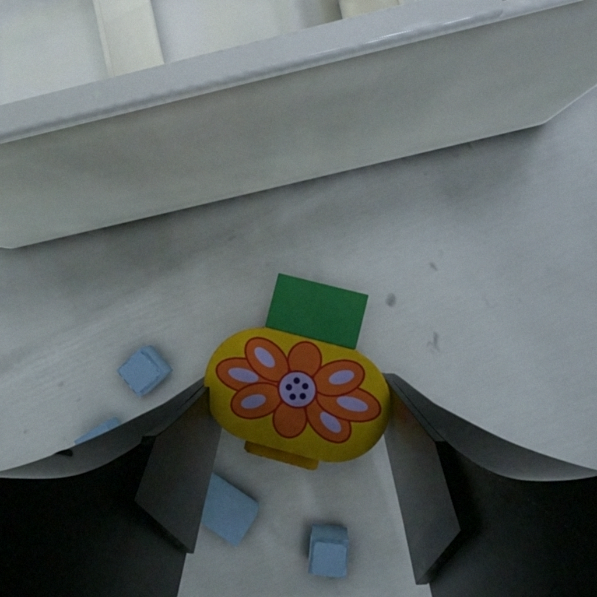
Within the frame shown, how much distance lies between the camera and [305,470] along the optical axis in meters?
0.171

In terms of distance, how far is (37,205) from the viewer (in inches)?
5.26

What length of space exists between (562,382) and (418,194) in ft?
0.350

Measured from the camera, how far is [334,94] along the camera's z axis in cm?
10.3

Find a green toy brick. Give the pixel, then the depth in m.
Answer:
(335, 326), 0.127 m

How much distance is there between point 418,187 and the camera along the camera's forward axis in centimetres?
17.5

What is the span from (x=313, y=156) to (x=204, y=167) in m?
0.042

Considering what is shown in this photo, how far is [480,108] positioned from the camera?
0.442ft

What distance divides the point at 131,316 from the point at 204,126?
0.348 feet

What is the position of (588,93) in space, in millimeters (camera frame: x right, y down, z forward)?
(134, -95, 174)

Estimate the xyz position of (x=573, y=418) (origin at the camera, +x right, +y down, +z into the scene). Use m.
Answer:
(0.123, 0.054, 0.168)

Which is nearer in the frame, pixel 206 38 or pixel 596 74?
pixel 596 74

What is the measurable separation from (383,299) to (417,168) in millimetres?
63

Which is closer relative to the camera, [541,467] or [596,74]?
[541,467]

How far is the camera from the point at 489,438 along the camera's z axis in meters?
0.083

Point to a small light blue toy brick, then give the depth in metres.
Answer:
(331, 559), 0.158 metres

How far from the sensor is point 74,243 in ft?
0.589

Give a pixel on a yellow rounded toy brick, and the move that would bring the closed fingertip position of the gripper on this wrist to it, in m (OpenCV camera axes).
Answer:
(301, 423), offset (0.001, 0.015, -0.016)

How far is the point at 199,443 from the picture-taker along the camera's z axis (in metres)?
0.116

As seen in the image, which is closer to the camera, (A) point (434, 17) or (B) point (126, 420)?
(A) point (434, 17)
